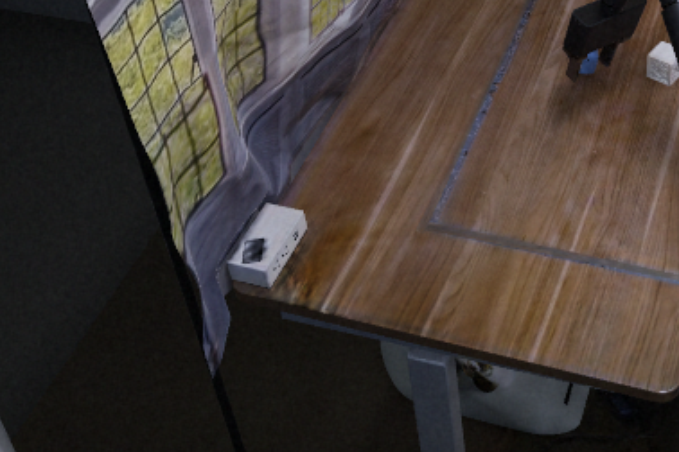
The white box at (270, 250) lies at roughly 2.0 metres from the camera.
